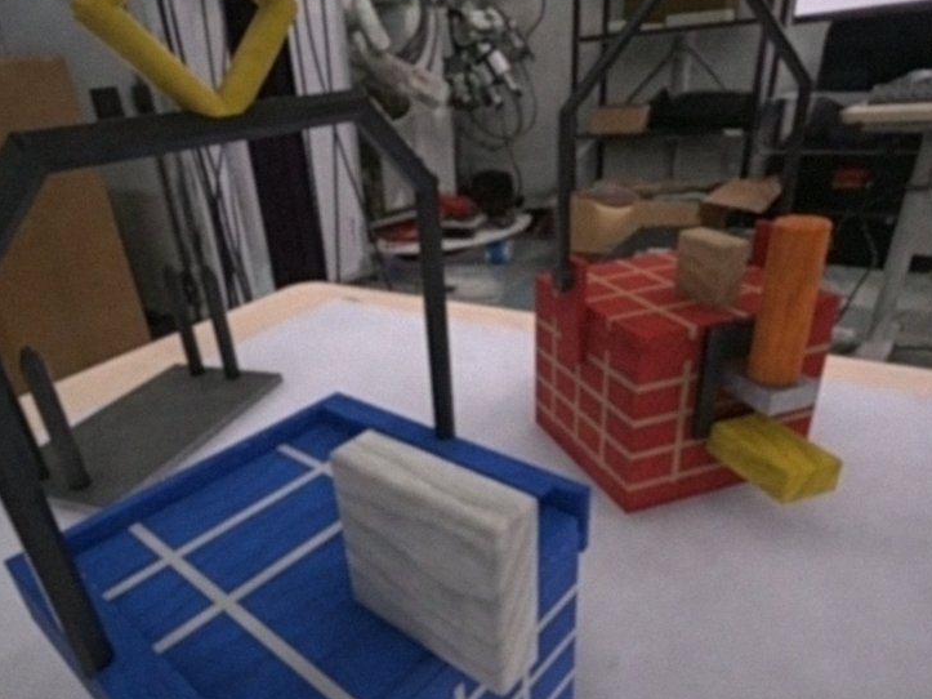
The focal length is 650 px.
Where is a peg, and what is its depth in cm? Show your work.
Position in the image: (786, 334)
Edge pixels: (770, 383), (803, 216)
Span in the image = sqrt((803 - 770)**2 + (383 - 216)**2) = 170 px
Physical span ~ 4.5 cm
Depth = focal length * physical span / span in the image = 650 * 4.5 / 170 = 17.2 cm
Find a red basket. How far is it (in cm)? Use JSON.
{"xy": [669, 432], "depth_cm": 20.5}
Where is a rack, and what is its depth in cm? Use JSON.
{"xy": [175, 404], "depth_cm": 31.3}
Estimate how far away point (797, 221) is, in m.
0.17
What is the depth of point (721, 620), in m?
0.17
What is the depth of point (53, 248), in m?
1.52
